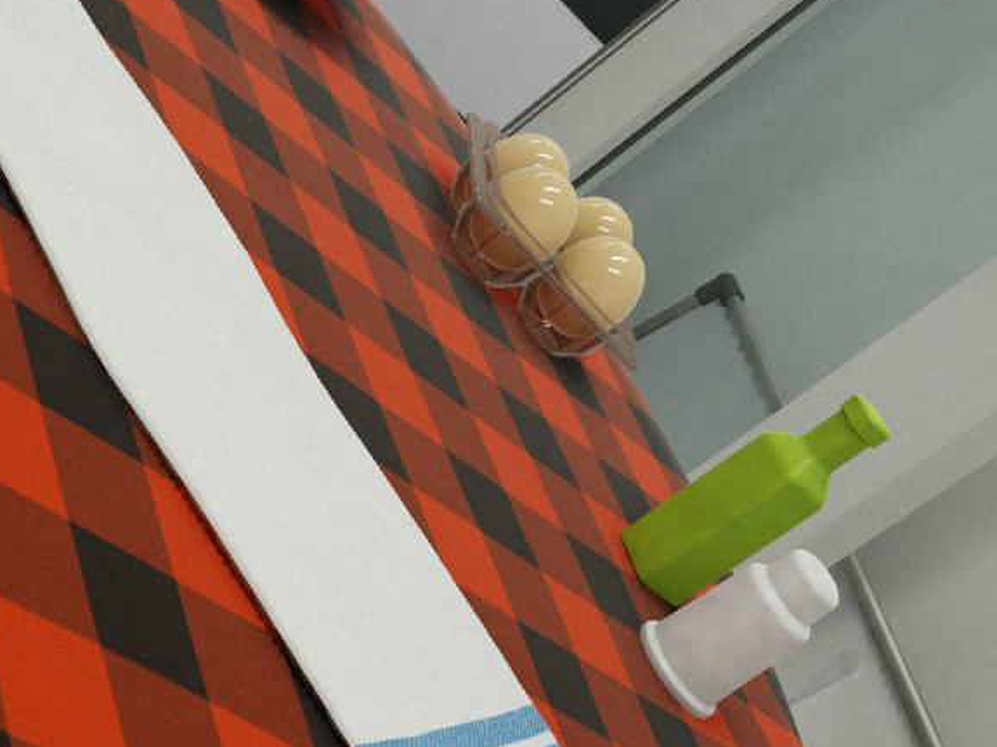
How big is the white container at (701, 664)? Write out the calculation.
Real size ≈ 7.7 cm
Opposite edges: (662, 681), (818, 559)
Size in pixels = √((818 - 662)² + (681 - 559)²) = 198 px
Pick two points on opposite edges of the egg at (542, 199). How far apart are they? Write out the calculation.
Real size ≈ 3.7 cm
Opposite edges: (516, 170), (570, 230)
Size in pixels = √((570 - 516)² + (230 - 170)²) = 81 px
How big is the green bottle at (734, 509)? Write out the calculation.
Real size ≈ 12.0 cm
Opposite edges: (636, 576), (879, 412)
Size in pixels = √((879 - 636)² + (576 - 412)²) = 293 px
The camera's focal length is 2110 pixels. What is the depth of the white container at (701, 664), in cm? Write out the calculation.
Distance from the camera = focal length · real size / size in pixels = 2110 · 7.7 / 198 = 82.1 cm
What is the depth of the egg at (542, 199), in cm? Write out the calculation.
Distance from the camera = focal length · real size / size in pixels = 2110 · 3.7 / 81 = 96.4 cm
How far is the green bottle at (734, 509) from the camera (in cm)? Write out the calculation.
Distance from the camera = focal length · real size / size in pixels = 2110 · 12.0 / 293 = 86.4 cm
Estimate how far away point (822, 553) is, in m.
1.826
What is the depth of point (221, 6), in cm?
92.1
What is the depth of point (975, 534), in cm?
194.2
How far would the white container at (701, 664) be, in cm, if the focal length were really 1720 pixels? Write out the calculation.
Distance from the camera = focal length · real size / size in pixels = 1720 · 7.7 / 198 = 66.9 cm
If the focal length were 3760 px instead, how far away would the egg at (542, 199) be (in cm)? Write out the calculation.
Distance from the camera = focal length · real size / size in pixels = 3760 · 3.7 / 81 = 171.8 cm
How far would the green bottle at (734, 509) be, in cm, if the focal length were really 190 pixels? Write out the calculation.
Distance from the camera = focal length · real size / size in pixels = 190 · 12.0 / 293 = 7.8 cm
